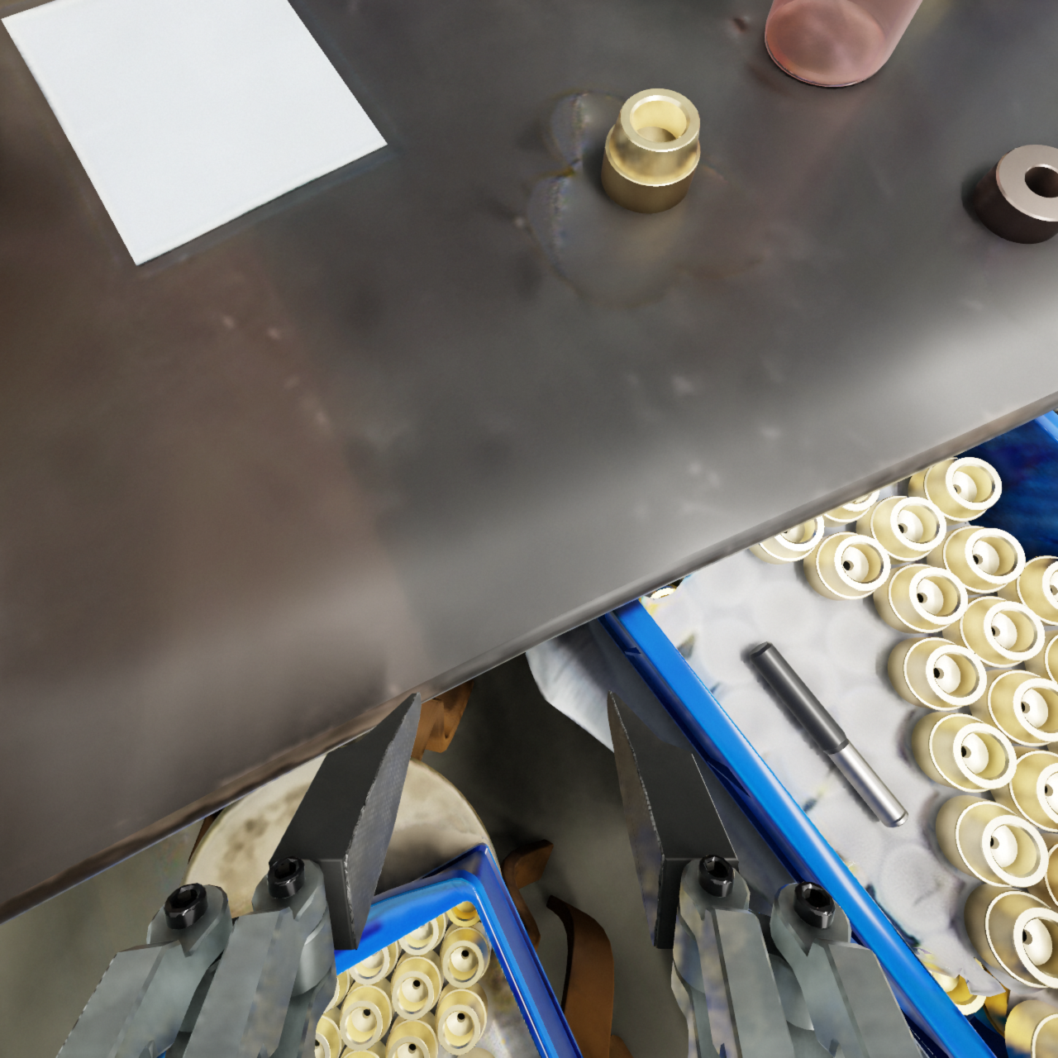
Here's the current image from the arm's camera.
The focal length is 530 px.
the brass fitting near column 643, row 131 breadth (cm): 4.0
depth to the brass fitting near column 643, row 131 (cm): 22.7
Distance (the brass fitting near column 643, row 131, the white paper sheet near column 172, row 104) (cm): 21.9
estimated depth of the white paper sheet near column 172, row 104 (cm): 24.8
